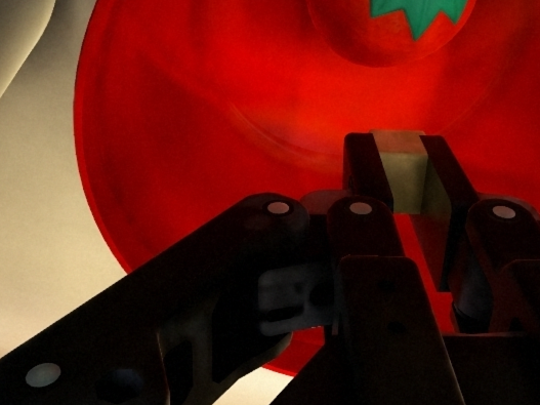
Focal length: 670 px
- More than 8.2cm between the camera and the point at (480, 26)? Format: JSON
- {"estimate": true}
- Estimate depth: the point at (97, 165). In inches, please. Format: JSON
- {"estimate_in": 5.7}
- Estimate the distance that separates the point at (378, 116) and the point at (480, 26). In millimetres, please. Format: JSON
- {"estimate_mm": 42}
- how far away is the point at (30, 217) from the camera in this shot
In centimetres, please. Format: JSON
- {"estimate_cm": 24.2}
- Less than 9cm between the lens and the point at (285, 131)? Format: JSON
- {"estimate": false}
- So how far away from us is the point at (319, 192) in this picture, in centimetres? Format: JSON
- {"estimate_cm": 13.8}
